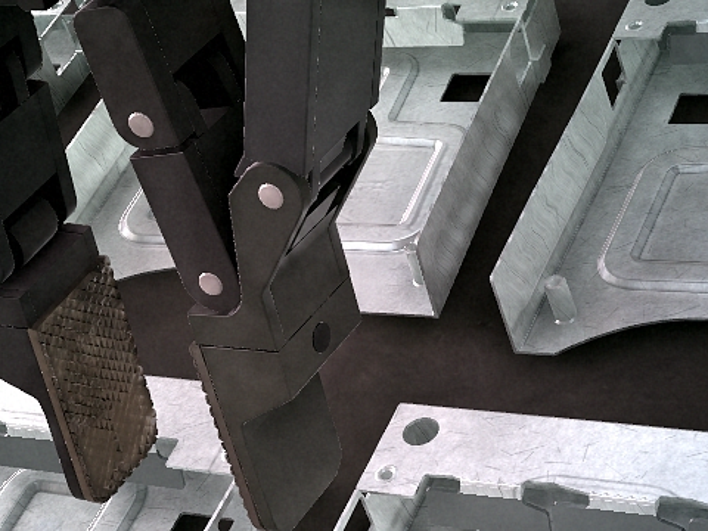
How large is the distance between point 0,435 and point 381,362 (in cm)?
9.1

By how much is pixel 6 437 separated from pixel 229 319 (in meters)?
0.16

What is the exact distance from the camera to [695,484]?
347mm

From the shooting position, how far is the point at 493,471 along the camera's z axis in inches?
14.35

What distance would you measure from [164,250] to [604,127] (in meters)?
0.12

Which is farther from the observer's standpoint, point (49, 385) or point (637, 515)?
point (637, 515)

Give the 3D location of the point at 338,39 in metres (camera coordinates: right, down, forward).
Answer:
(-0.002, -0.030, 0.248)

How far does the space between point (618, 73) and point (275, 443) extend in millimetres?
243

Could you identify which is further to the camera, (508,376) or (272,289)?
(508,376)

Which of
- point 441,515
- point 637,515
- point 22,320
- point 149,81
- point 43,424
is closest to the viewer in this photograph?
point 149,81

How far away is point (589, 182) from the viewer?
46.4cm

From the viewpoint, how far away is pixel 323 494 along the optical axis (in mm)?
412

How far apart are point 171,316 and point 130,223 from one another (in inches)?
1.52

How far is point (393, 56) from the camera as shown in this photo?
0.53 meters

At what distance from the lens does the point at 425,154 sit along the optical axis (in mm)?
495

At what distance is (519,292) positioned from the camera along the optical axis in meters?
0.43

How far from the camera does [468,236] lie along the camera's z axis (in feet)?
1.52

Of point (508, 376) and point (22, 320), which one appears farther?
point (508, 376)

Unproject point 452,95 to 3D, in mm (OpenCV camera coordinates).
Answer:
(27, -48, 526)

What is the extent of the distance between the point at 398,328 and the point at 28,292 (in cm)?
16.9

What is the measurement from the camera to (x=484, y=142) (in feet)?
1.56

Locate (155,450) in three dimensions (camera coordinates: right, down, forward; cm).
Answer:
(-4.2, 4.0, 40.1)

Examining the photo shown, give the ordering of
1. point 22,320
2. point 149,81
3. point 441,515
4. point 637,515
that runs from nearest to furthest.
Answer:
point 149,81, point 22,320, point 637,515, point 441,515
